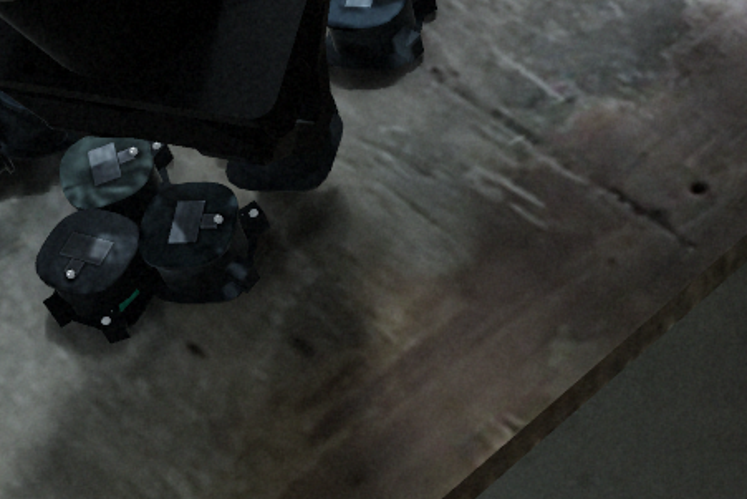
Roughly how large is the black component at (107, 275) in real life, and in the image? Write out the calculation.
Actual size ≈ 3.9 cm
Edges: (38, 254), (153, 290)
Size in pixels = √((153 − 38)² + (290 − 254)²) = 121 px
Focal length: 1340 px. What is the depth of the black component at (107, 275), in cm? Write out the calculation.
Distance = focal length × actual size / size in pixels = 1340 × 3.9 / 121 = 43.2 cm
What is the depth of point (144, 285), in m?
0.443
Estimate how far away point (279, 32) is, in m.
0.314
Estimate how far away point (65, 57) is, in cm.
32.0
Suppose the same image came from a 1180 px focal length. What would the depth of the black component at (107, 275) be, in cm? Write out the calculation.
Distance = focal length × actual size / size in pixels = 1180 × 3.9 / 121 = 38.0 cm
